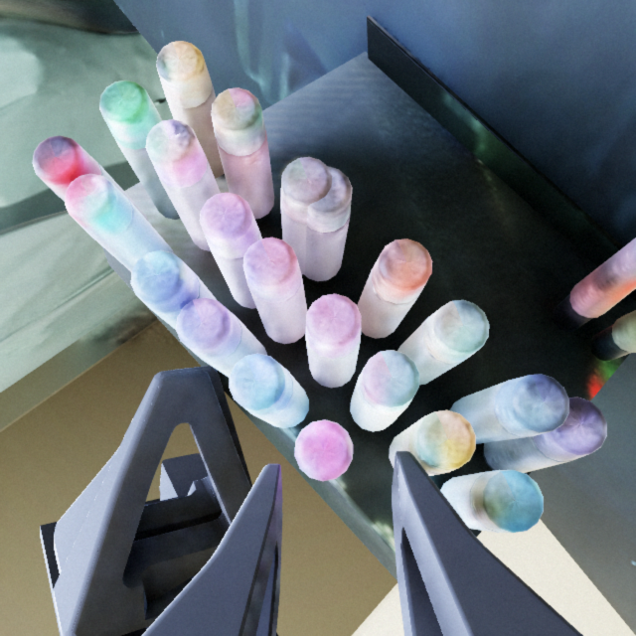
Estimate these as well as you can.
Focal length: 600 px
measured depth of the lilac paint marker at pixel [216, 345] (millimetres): 123
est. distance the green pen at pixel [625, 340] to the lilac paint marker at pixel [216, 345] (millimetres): 119
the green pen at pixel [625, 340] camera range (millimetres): 171
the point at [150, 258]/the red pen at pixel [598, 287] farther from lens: red pen at pixel [598, 287]
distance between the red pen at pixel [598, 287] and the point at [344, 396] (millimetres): 75
